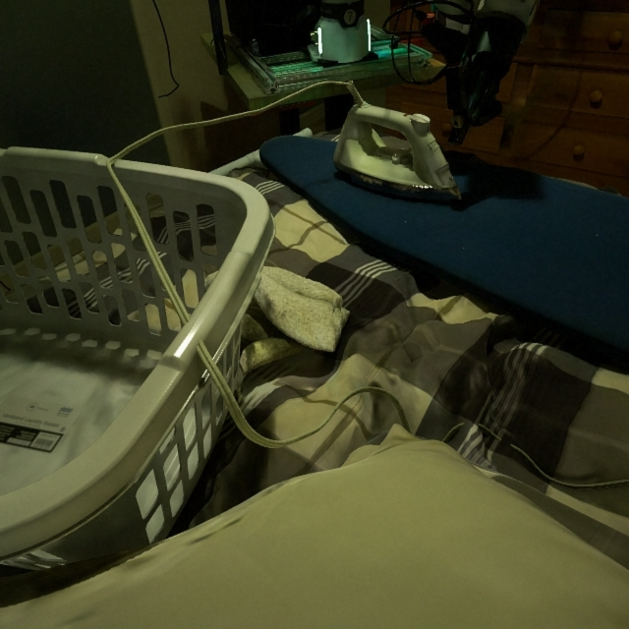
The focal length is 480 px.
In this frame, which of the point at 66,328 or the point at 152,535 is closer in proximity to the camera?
the point at 152,535

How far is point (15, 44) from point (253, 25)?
0.835 metres

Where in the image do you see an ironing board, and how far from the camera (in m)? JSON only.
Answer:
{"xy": [514, 232], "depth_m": 0.741}

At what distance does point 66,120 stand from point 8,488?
69.73 inches

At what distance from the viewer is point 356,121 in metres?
0.865

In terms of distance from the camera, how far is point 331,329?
62.5cm

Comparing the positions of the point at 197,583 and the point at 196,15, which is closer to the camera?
the point at 197,583

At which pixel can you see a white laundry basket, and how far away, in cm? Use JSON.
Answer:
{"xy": [70, 480], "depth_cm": 25.3}

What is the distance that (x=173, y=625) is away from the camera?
0.651 ft

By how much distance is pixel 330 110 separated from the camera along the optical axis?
152.5 cm

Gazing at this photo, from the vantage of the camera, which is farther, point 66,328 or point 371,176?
point 371,176

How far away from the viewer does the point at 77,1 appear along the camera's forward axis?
176.0cm

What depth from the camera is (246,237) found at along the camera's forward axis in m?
0.418

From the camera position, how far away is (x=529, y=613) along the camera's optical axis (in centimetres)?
19.5

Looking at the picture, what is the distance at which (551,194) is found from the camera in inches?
32.17

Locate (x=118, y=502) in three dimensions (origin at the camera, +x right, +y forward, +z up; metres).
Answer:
(-0.134, 0.330, -0.128)

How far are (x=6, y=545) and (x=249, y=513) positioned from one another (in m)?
0.124

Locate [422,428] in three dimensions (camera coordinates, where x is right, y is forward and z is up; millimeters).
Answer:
(118, 531, -125)

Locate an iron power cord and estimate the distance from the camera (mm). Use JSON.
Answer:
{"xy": [181, 312], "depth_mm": 339}

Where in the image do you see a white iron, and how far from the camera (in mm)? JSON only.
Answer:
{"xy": [350, 154], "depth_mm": 878}

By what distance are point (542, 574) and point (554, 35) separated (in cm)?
216.1

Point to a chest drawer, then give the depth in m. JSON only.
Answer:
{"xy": [601, 91], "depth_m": 1.852}
